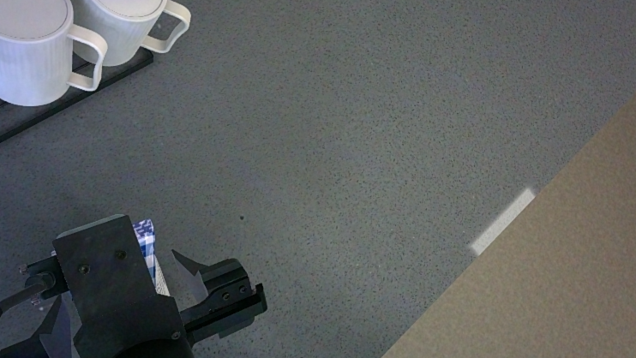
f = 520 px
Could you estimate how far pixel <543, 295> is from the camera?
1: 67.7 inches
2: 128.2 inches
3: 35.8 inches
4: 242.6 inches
1
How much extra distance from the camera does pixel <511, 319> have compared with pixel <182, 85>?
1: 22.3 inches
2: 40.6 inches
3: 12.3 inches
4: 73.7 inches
2
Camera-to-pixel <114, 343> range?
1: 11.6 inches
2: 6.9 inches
1
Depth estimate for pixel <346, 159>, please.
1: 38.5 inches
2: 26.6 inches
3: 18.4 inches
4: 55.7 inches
2
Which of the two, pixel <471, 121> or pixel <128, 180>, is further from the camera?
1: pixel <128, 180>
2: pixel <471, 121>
2
